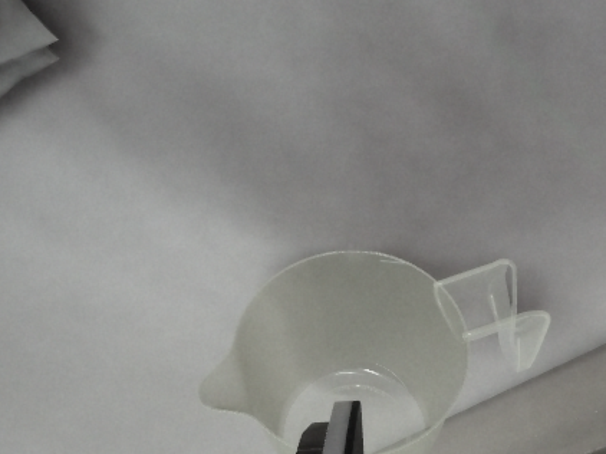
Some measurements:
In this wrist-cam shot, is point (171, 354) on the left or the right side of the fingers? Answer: Left
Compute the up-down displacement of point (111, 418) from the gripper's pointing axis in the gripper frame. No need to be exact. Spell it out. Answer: Down: eight centimetres
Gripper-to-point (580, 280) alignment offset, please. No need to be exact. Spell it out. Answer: Right: four centimetres, then up: one centimetre
